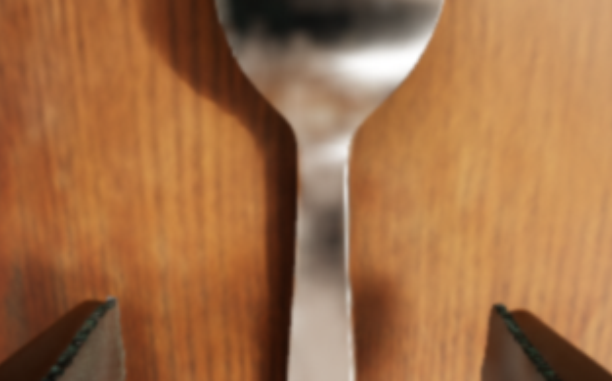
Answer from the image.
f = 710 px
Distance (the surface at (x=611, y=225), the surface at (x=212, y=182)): 6 centimeters
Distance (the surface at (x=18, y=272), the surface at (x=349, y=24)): 7 centimeters
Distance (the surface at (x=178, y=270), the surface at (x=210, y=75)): 3 centimeters
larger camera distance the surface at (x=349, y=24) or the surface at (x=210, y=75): the surface at (x=210, y=75)
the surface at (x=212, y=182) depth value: 11 centimeters
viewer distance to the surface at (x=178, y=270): 11 centimeters
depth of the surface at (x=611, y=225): 11 centimeters
